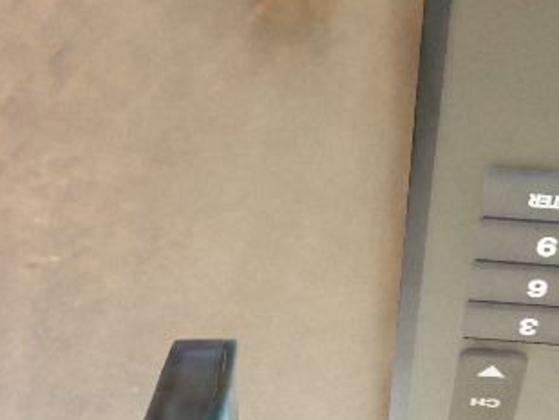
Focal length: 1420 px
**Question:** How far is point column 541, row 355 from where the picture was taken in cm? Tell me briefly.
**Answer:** Estimated at 15.6 cm.

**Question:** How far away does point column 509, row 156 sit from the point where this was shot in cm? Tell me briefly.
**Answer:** Estimated at 12.8 cm.

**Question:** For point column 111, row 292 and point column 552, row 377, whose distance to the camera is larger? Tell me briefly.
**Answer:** Point column 111, row 292, by depth.

